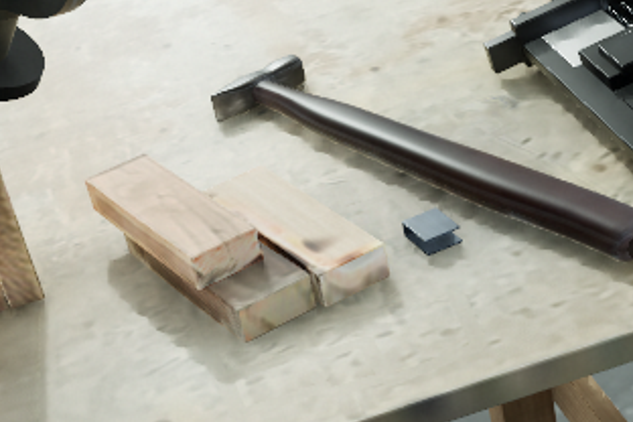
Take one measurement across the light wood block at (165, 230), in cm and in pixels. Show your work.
True size ≈ 5.2 cm
Endpoints: (148, 253), (197, 189)
Size in the image = √((197 - 148)² + (253 - 189)²) = 81 px
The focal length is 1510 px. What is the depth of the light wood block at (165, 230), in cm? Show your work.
Depth = focal length × true size / size in the image = 1510 × 5.2 / 81 = 96.9 cm
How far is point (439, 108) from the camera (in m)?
1.09
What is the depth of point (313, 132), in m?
1.10
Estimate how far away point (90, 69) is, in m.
1.29
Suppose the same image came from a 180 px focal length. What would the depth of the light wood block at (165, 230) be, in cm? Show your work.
Depth = focal length × true size / size in the image = 180 × 5.2 / 81 = 11.6 cm
